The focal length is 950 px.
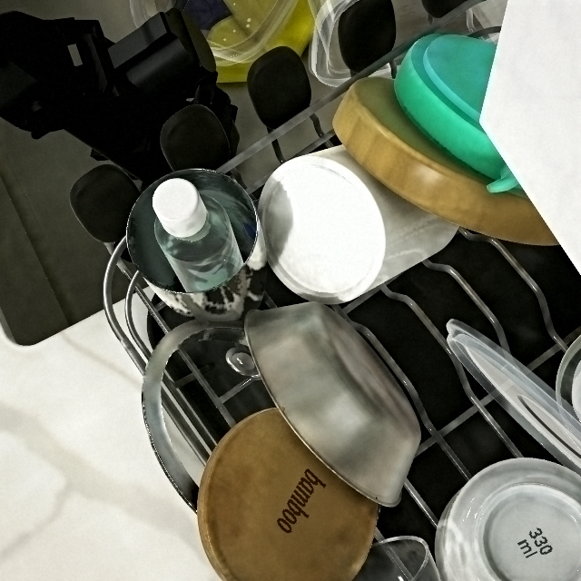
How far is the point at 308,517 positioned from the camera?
1.467 feet

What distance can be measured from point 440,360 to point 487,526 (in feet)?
0.606

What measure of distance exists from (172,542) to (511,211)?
29.9cm

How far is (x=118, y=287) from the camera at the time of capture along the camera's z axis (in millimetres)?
899

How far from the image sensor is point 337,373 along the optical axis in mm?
458

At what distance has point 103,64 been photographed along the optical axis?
0.706m

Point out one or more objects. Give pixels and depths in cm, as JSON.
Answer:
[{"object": "clear lid", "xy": [523, 407], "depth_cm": 50.6}, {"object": "silver metal cookware", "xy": [366, 411], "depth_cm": 45.7}, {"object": "dish rack", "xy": [194, 134], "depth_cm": 53.8}]

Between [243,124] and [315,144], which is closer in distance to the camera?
[315,144]

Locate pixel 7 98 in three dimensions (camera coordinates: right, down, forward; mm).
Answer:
(-197, -134, 661)

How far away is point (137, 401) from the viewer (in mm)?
628

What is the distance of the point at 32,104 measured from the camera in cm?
67.5

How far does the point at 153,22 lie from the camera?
698 millimetres

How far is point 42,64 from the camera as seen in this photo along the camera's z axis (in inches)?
26.11

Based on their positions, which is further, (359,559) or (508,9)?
(359,559)

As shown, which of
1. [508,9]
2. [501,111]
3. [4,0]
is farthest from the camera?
[4,0]

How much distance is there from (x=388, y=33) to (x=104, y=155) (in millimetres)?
306

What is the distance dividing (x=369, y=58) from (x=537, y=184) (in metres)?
0.353

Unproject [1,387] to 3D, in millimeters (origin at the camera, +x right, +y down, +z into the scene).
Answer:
(-194, 65, 638)
